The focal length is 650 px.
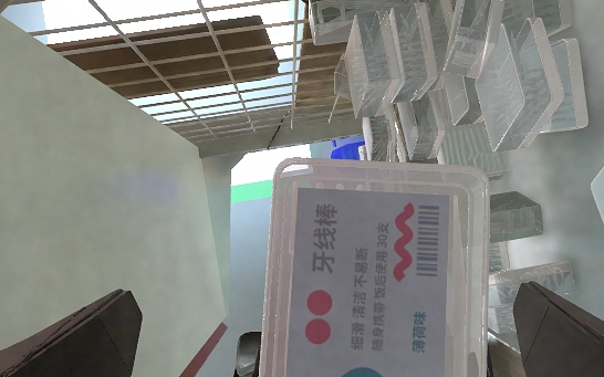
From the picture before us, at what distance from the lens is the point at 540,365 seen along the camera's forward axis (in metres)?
0.13

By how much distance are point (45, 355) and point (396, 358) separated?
8.3 cm

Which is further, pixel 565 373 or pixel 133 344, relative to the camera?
pixel 133 344

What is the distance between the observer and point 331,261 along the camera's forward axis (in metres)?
0.16

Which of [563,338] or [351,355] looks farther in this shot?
[351,355]

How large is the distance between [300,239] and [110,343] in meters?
0.05

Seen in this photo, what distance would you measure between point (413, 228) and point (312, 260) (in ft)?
0.09

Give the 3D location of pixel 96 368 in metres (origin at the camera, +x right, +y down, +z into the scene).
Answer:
(-0.040, 0.035, 0.129)

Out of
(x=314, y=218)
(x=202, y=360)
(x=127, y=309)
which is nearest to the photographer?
(x=127, y=309)

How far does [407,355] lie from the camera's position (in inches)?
6.27

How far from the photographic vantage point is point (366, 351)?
160 millimetres

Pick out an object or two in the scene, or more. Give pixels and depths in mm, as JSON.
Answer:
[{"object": "floss pick box", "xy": [418, 116], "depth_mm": 542}]

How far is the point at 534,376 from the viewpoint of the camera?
0.437 ft

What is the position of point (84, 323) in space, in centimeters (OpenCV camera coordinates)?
(-4.0, 2.5, 12.4)

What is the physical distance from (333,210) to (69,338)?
7.2 centimetres

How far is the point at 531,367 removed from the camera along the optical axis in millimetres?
135

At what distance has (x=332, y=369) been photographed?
160mm

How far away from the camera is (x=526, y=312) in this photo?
139 millimetres
